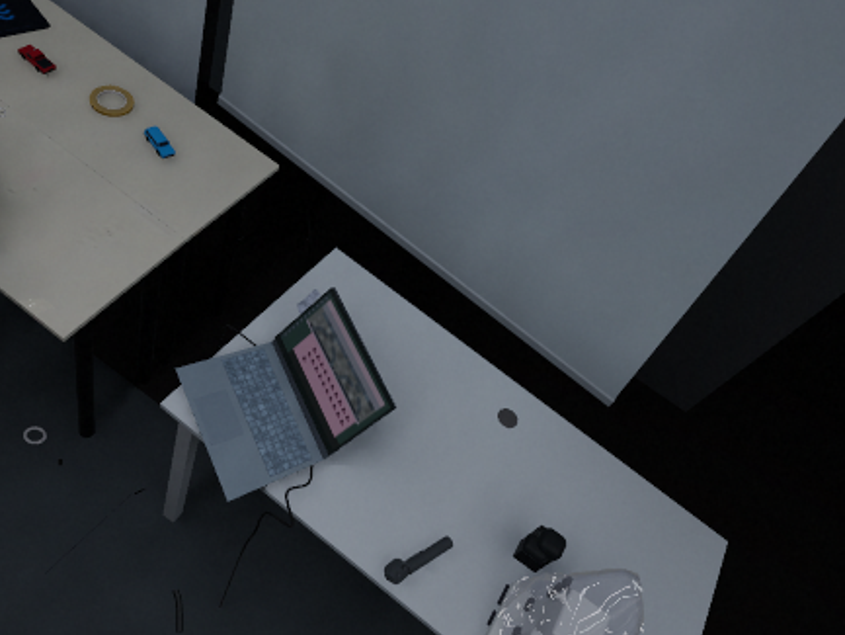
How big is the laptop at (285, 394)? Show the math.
Real span ≈ 40.7 cm
Edges: (203, 438), (368, 352)
Span in the image = √((368 - 203)² + (438 - 352)²) = 186 px
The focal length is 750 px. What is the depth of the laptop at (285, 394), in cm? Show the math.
Distance = focal length × real span / span in the image = 750 × 40.7 / 186 = 164.1 cm
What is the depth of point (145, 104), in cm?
212.9
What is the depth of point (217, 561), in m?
2.221
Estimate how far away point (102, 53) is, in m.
2.197
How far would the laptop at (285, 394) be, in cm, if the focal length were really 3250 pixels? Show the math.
Distance = focal length × real span / span in the image = 3250 × 40.7 / 186 = 711.2 cm
